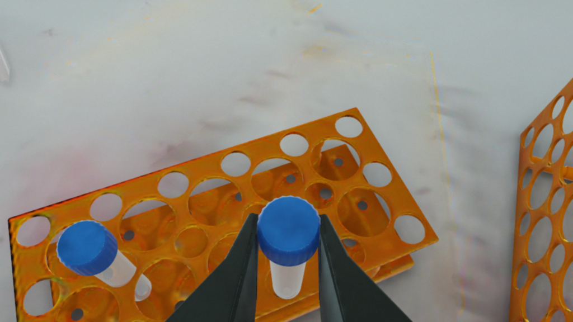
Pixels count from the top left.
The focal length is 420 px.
The horizontal offset in the image from the tool tip to the orange rack near column 516, row 305 is 14 centimeters to the right.
Per the wrist feed, pointing the jaws at the orange rack near column 516, row 305 needs a move down.
Counting only the direction the gripper points, the orange rack near column 516, row 305 is ahead of the jaw tips by 9 centimeters.
